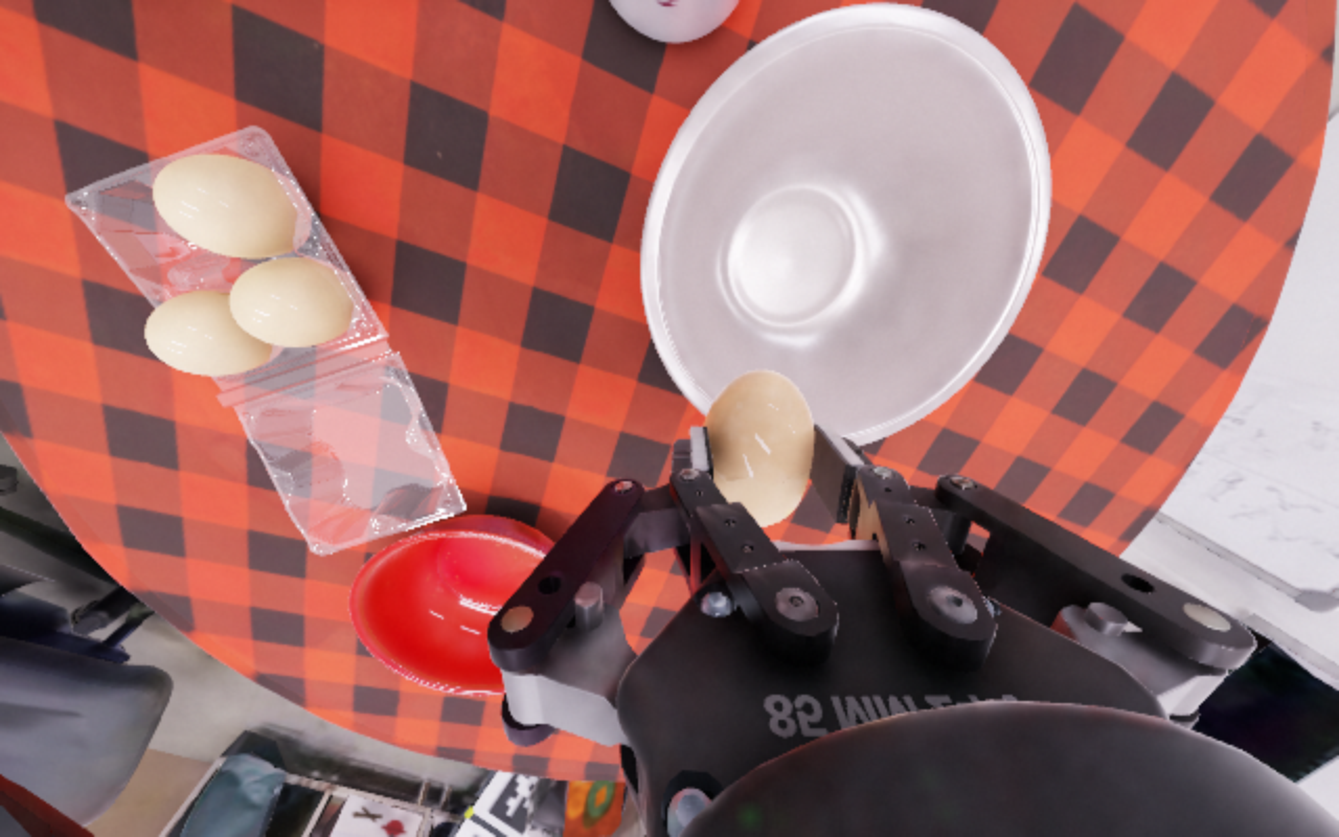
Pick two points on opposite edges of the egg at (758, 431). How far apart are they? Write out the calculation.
Actual size ~ 4.0 cm
Edge pixels: (758, 370), (758, 480)
Size in pixels = 480 - 370 = 110 px
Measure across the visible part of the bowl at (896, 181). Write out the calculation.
Actual size ~ 19.4 cm
Edge pixels: (654, 180), (1041, 255)
Size in pixels = sqrt((1041 - 654)**2 + (255 - 180)**2) = 394 px
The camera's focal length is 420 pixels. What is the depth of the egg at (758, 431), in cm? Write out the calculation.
Depth = focal length * actual size / size in pixels = 420 * 4.0 / 110 = 15.3 cm
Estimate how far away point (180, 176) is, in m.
0.179
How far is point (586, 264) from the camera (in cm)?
26.6
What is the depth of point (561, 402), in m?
0.302
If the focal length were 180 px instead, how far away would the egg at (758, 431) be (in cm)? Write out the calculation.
Depth = focal length * actual size / size in pixels = 180 * 4.0 / 110 = 6.5 cm
